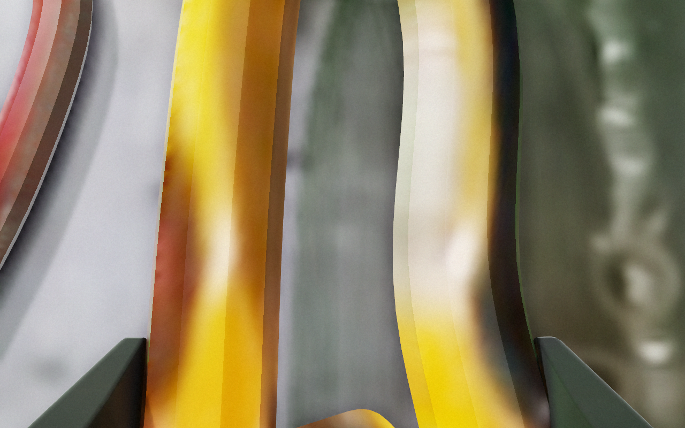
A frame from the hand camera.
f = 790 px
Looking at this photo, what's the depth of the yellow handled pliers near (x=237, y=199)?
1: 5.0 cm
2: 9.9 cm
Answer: 2: 9.9 cm
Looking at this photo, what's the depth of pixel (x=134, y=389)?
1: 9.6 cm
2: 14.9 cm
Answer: 1: 9.6 cm
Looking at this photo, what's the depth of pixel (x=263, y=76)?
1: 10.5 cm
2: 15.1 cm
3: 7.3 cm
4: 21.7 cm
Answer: 1: 10.5 cm
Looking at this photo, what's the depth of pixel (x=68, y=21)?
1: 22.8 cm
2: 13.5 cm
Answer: 2: 13.5 cm
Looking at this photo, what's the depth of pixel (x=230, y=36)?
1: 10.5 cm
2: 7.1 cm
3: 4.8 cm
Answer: 1: 10.5 cm
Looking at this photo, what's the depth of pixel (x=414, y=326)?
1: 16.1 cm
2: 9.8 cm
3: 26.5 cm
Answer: 2: 9.8 cm
